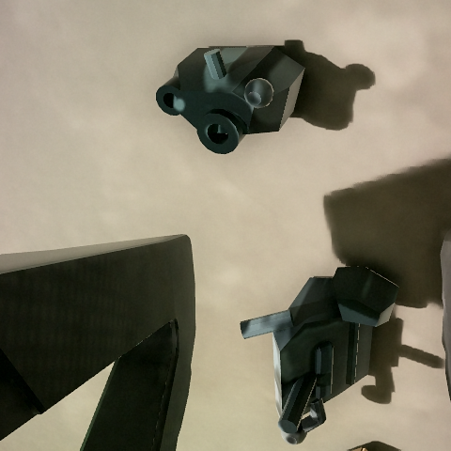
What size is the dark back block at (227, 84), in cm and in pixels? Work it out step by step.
Real span ≈ 1.6 cm
Opposite edges: (190, 54), (280, 128)
Apparent span = √((280 − 190)² + (128 − 54)²) = 117 px
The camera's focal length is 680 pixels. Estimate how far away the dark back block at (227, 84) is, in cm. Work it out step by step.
Depth = focal length × real span ÷ apparent span = 680 × 1.6 ÷ 117 = 9.3 cm
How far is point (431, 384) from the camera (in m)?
0.122
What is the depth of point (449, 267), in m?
0.090
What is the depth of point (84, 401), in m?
0.161
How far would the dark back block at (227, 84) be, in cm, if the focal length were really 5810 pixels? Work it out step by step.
Depth = focal length × real span ÷ apparent span = 5810 × 1.6 ÷ 117 = 79.5 cm
